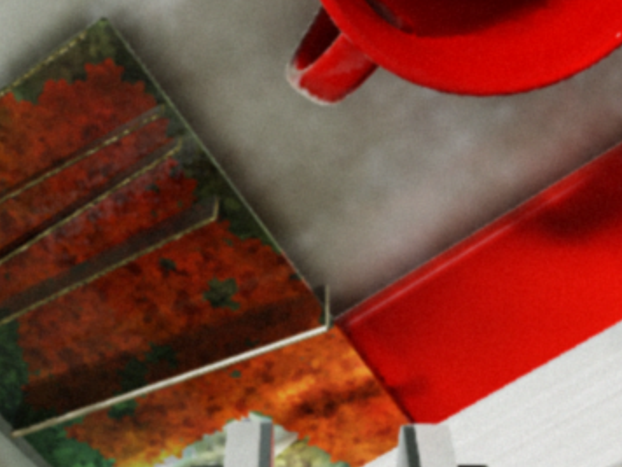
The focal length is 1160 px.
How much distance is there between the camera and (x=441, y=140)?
37.7 centimetres

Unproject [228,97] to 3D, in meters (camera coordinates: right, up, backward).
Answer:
(-0.026, 0.043, -0.368)

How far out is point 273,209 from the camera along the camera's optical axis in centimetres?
38.6

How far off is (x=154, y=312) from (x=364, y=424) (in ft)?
0.279

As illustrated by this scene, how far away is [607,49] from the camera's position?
27.9cm

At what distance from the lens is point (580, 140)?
1.240 ft

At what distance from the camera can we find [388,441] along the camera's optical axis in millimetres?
414

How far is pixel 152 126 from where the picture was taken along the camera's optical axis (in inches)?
14.05

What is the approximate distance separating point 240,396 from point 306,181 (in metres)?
0.082

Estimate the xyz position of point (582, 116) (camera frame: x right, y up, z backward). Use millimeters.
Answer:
(86, 37, -374)

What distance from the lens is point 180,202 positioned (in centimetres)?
36.9

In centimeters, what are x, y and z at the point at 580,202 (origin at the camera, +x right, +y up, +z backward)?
(8.6, 1.0, -37.6)

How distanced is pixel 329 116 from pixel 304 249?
4.8 centimetres

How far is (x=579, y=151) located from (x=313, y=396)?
122mm

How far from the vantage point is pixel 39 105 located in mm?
355

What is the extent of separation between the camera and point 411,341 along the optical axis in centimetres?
39.9
